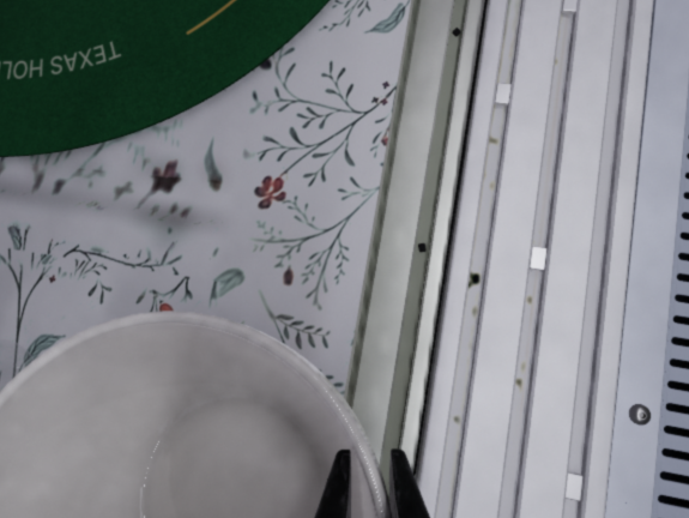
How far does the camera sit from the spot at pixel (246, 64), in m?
It's about 0.250 m away.
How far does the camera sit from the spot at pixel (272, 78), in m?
It's about 0.249 m away.
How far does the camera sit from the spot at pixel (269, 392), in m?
It's about 0.152 m away.
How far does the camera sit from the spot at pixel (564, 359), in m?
It's about 0.207 m away.
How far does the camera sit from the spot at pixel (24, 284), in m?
It's about 0.249 m away.
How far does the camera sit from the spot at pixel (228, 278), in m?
It's about 0.233 m away.
